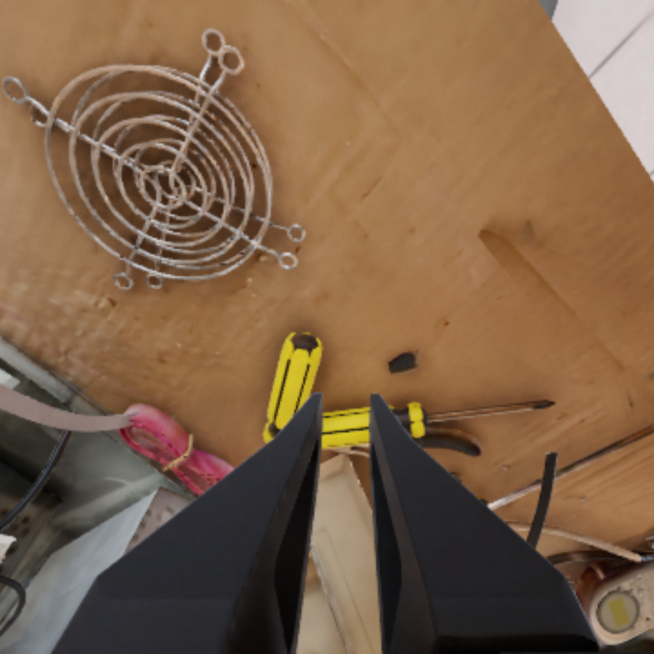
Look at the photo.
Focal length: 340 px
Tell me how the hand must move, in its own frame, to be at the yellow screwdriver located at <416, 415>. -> right 1.5 in, down 2.2 in, forward 2.1 in
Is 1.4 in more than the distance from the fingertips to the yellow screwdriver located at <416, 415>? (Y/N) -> N
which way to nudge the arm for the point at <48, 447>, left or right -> left
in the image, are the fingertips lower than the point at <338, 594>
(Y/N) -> N
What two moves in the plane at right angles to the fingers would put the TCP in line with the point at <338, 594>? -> left 0.4 in, down 6.9 in
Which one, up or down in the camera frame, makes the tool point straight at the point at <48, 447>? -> down
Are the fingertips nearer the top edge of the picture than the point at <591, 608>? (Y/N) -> Y
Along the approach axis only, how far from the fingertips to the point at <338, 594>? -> 0.7 in
